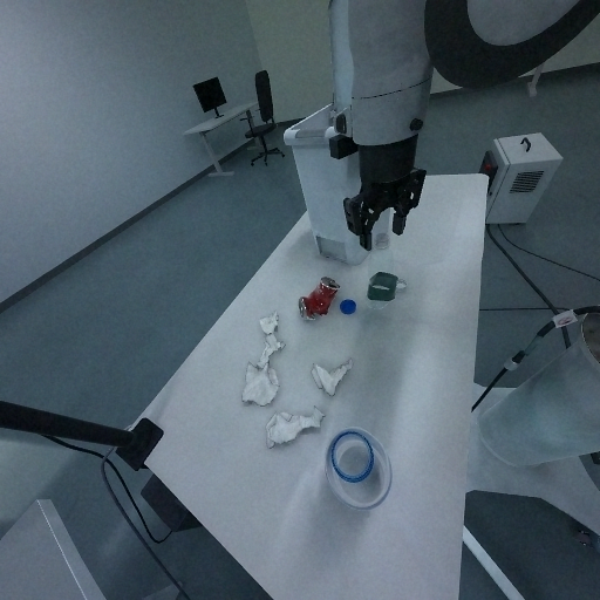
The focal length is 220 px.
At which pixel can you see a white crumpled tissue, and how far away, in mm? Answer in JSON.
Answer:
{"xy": [259, 393], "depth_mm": 449}

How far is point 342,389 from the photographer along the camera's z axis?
431 mm

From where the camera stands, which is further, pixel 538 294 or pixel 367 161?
pixel 538 294

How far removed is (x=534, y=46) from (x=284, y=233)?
223.9cm

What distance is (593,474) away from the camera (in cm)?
77.6

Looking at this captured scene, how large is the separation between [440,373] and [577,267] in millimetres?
1651

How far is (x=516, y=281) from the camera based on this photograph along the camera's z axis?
1.324 meters

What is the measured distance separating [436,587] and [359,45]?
0.604m

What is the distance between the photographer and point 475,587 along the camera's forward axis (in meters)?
0.685

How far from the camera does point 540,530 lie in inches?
28.55

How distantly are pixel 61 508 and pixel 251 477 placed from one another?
151.4 centimetres

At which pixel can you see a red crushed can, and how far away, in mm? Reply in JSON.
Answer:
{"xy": [318, 301], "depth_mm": 558}

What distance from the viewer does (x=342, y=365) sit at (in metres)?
0.448

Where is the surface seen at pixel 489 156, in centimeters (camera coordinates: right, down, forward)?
(133.3, -101.1, 156.0)

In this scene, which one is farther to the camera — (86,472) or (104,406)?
(104,406)

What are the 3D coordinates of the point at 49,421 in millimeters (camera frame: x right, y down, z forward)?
(-361, 175, 320)

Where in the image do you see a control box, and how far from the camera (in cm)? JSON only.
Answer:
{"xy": [520, 168], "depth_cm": 135.5}

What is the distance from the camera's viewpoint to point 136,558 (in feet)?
2.997

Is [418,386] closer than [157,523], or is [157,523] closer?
[418,386]

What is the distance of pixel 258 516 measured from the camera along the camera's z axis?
0.340m
